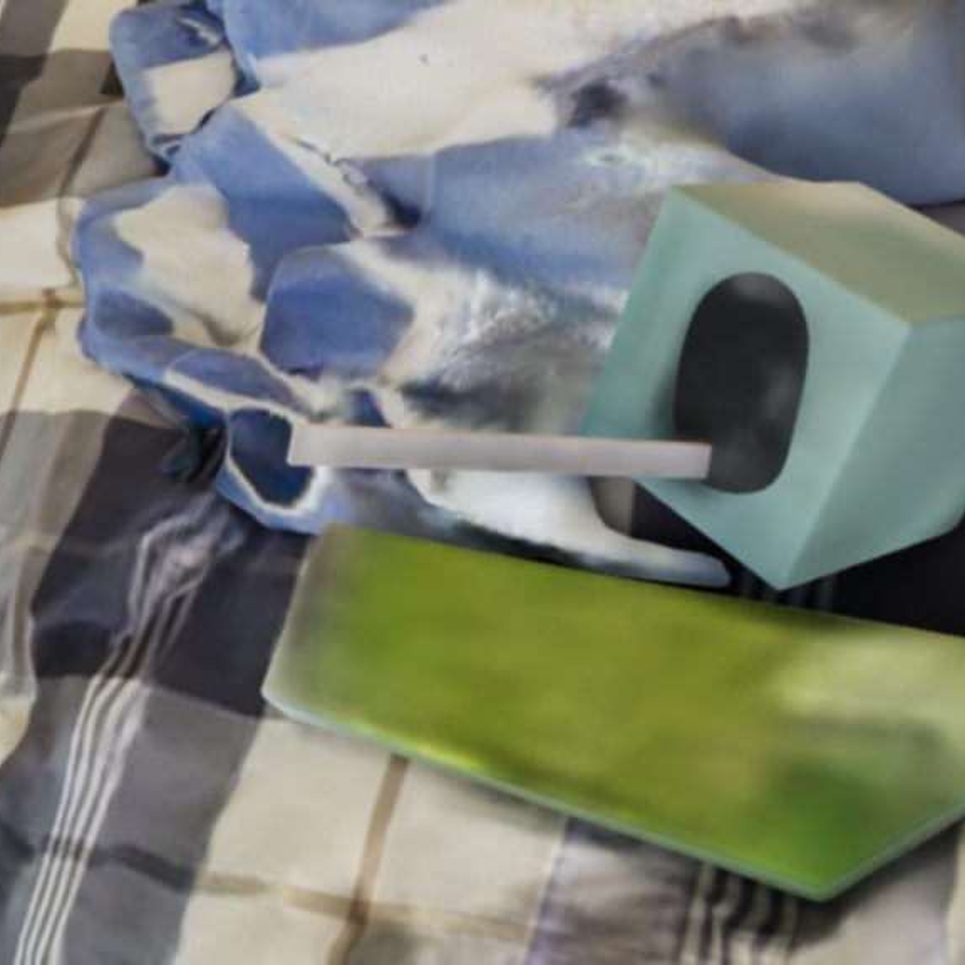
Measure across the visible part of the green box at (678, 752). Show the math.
Real span ≈ 10.0 cm
Opposite edges: (662, 845), (708, 593)
Span in pixels = √((708 - 662)² + (845 - 593)²) = 256 px
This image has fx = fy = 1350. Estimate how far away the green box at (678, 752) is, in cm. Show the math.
Distance = focal length × real span / span in pixels = 1350 × 10.0 / 256 = 52.7 cm
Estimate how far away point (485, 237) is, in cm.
61.2
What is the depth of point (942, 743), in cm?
48.3
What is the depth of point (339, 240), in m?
0.72
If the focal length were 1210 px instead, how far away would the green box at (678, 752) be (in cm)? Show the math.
Distance = focal length × real span / span in pixels = 1210 × 10.0 / 256 = 47.3 cm
